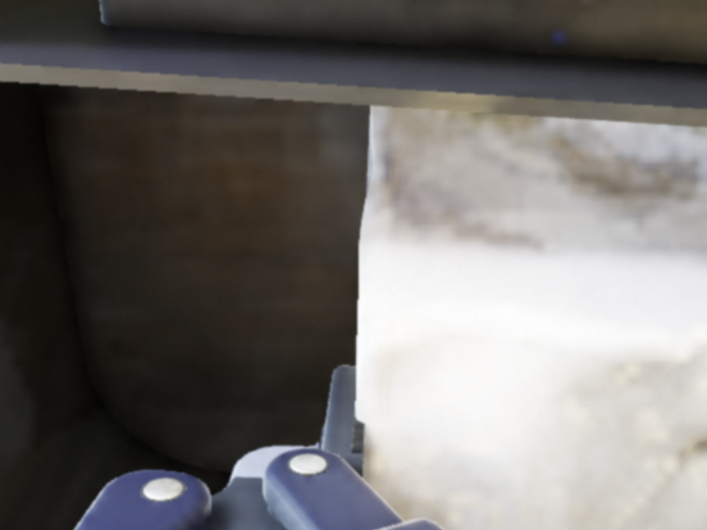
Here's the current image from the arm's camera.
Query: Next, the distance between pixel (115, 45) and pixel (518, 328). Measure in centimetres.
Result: 6.1 cm
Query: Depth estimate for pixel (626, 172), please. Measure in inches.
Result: 6.0 in
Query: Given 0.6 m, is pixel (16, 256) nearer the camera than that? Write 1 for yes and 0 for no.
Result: 1
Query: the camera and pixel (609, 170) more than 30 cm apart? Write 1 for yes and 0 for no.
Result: 0
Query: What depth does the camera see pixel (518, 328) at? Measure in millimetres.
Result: 114 mm
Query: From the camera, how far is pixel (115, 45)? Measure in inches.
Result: 4.0 in
